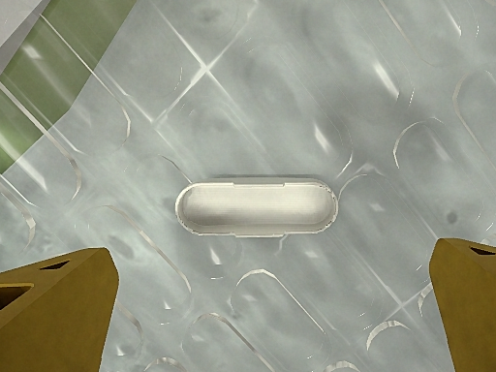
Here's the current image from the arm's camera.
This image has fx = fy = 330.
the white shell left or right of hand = left
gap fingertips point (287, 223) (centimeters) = 5.6
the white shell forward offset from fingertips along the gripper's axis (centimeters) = 5.1
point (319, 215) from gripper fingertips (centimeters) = 5.7
